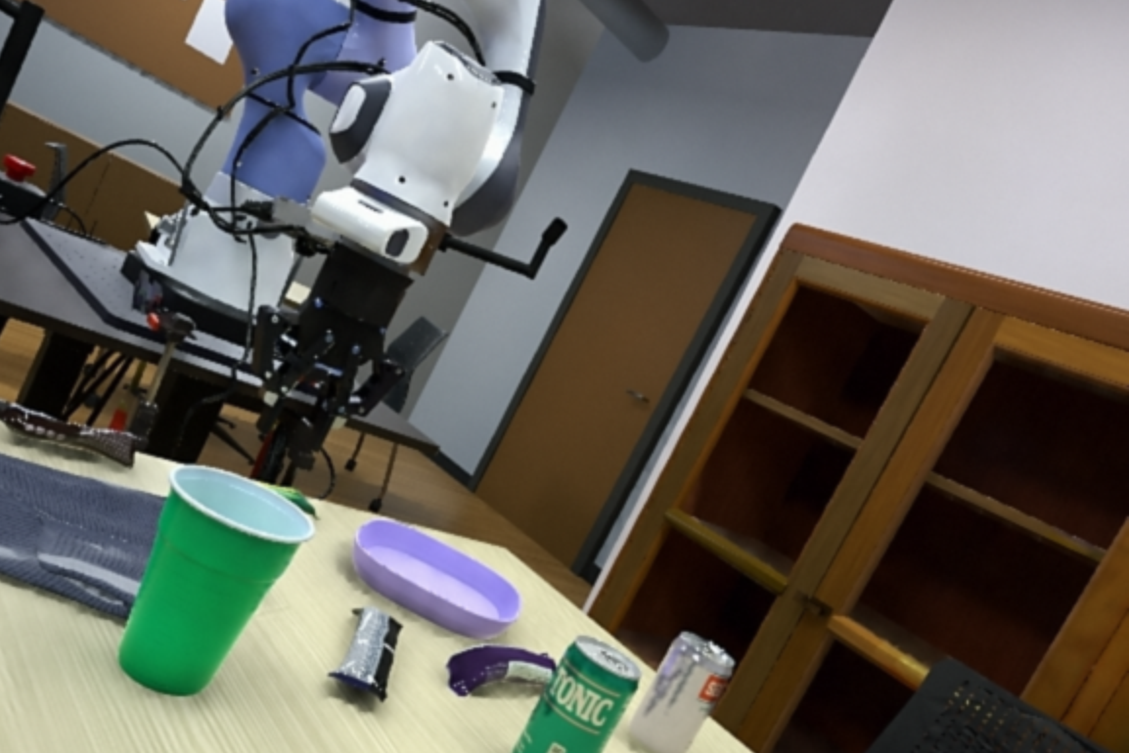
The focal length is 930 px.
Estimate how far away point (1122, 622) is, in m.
1.355
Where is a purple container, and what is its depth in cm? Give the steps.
Position in the image: (490, 605)
Endpoints: (354, 539), (512, 622)
Apparent span = √((512 − 354)² + (622 − 539)²) = 178 px
Real span ≈ 17.9 cm
Distance = focal length × real span / apparent span = 930 × 17.9 / 178 = 93.5 cm
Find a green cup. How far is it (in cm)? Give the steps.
Position in the image: (206, 599)
Endpoints: (185, 695), (248, 479)
Apparent span = √((248 − 185)² + (695 − 479)²) = 225 px
Real span ≈ 13.6 cm
Distance = focal length × real span / apparent span = 930 × 13.6 / 225 = 56.2 cm
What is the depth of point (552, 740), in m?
0.648
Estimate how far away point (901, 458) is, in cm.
165.4
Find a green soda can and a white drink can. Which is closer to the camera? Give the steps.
Green soda can: at (591, 716), depth ≈ 64.2 cm
White drink can: at (683, 705), depth ≈ 81.3 cm
Compare the depths: 64.2 < 81.3
Closer to the camera: green soda can
